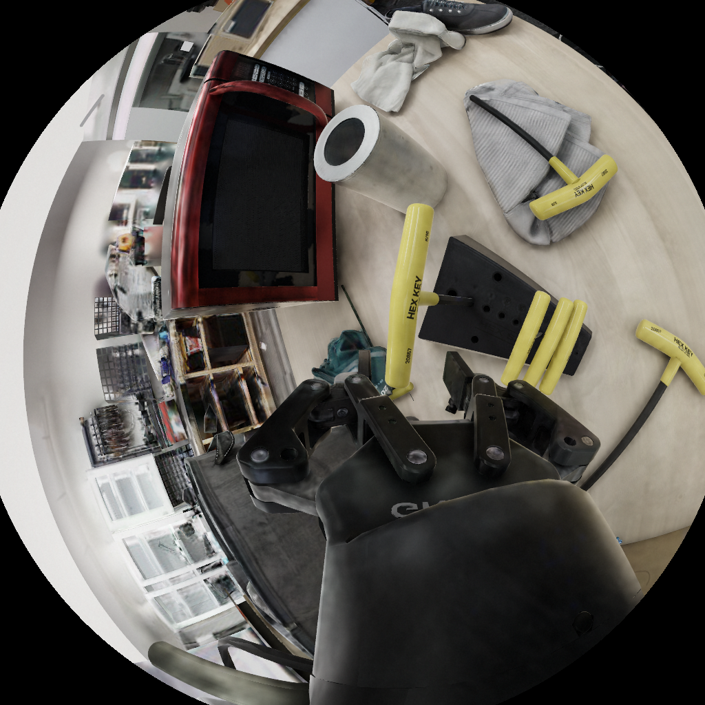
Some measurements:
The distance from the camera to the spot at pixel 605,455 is 19.3 centimeters.
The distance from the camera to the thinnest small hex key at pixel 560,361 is 15.3 centimeters.
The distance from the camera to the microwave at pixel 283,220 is 34.4 centimeters.
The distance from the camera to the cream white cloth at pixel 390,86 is 27.8 centimeters.
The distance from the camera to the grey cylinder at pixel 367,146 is 19.8 centimeters.
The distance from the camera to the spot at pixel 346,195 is 42.2 centimeters.
